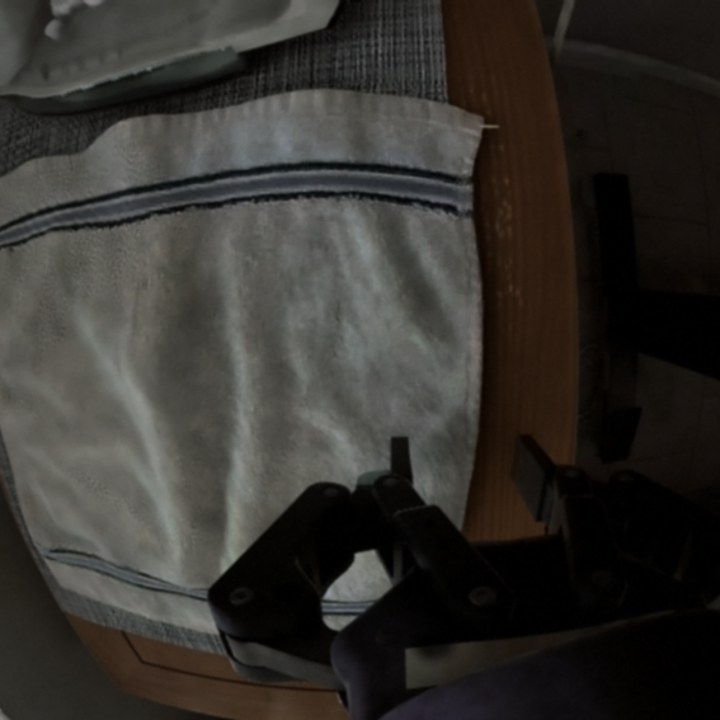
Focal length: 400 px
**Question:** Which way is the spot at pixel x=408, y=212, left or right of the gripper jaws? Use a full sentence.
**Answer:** From the hand's current position, the spot at pixel x=408, y=212 is to the left.

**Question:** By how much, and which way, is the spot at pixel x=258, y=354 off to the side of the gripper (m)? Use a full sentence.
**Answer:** The left/right gap between the gripper fingers and the spot at pixel x=258, y=354 measures 0.088 m left.

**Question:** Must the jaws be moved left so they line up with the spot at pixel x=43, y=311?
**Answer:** Yes

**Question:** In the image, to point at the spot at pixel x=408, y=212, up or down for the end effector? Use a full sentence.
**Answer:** Going by the hand-eye camera, the hand must shift toward the spot at pixel x=408, y=212 up.

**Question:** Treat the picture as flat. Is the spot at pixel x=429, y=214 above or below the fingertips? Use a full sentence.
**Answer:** In the picture, the spot at pixel x=429, y=214 is above the fingertips.

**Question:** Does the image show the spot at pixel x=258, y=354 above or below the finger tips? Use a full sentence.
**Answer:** The spot at pixel x=258, y=354 appears above the finger tips in the image.

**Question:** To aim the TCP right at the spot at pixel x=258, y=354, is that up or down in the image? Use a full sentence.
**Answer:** In the wrist camera image, pointing straight at the spot at pixel x=258, y=354 requires the gripper to move up.

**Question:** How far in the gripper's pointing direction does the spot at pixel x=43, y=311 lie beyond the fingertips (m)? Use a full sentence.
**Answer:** To be level with the spot at pixel x=43, y=311, the gripper must still advance 0.009 m.

